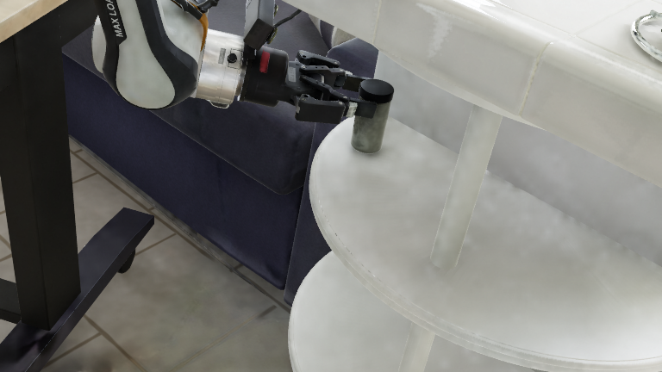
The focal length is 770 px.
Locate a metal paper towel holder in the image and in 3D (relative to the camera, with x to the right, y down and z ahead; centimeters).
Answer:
(646, 46), at (25.0, -11.1, 60.9)

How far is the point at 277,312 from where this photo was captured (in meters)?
1.623

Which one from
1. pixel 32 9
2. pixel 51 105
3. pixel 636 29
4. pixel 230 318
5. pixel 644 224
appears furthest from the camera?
pixel 230 318

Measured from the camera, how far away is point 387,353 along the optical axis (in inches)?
43.44

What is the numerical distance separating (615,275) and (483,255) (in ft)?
0.511

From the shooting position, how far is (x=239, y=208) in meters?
1.662

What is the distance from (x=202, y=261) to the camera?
1.719 metres

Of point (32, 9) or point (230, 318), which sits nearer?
point (32, 9)

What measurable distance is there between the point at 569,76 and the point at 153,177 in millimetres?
1398

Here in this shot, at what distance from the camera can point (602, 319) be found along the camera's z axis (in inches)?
32.58

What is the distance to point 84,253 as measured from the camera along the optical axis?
1500 millimetres

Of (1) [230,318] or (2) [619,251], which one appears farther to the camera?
(1) [230,318]

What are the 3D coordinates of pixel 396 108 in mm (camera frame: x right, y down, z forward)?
(94, -111, 1109)

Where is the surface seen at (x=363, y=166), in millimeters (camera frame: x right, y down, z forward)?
(42, -25, 1005)

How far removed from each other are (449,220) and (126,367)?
86.7 centimetres

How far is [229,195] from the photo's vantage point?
1.666 metres

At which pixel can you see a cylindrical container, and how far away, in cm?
[372,134], 101.1 cm

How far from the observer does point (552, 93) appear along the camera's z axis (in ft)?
1.948

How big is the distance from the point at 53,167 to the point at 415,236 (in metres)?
0.614
